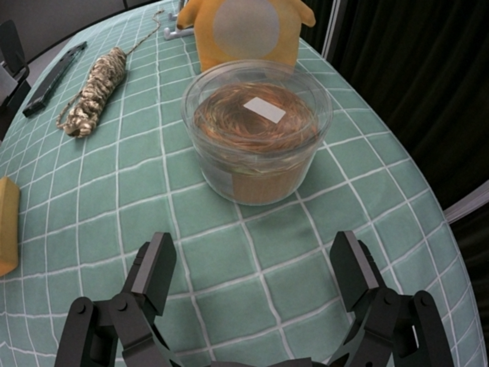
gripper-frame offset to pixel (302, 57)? Right 3.0 inches, then up 3.9 inches, then forward 9.2 inches.
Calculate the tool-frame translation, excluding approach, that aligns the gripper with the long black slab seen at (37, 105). Left 14.2 inches, then up 3.2 inches.
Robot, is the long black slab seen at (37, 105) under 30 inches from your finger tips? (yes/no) Yes.
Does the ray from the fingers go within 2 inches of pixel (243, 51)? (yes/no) No.
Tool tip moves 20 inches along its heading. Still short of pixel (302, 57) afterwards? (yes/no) No.
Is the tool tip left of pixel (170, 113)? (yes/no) No.
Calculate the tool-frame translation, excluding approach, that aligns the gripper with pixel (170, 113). Left 3.2 inches, then up 1.5 inches.
